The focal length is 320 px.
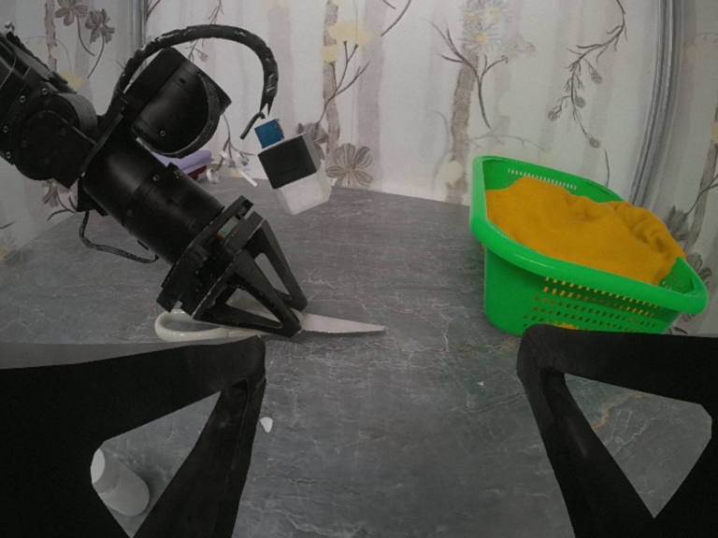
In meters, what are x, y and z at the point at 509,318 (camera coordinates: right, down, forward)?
(0.133, 0.043, 0.255)

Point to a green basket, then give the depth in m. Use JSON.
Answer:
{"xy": [506, 267], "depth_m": 0.231}

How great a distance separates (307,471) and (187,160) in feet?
2.080

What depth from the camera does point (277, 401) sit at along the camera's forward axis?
0.210 m

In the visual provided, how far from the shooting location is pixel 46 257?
357 mm

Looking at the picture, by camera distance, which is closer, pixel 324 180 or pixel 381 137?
pixel 324 180

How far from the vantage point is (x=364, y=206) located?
0.519 meters

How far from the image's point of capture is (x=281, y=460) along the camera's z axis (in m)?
0.171

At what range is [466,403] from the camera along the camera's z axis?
212mm

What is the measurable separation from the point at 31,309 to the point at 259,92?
59.8cm

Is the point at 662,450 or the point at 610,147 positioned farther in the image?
the point at 610,147

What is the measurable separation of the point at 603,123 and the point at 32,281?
3.334ft

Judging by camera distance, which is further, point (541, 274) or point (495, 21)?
point (495, 21)

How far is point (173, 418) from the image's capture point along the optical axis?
18.5 cm

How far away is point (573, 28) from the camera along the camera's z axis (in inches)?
14.11

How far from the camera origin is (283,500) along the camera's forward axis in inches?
5.86

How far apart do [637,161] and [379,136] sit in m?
0.537

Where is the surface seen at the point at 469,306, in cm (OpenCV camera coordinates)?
(11.3, 3.9, 30.9)
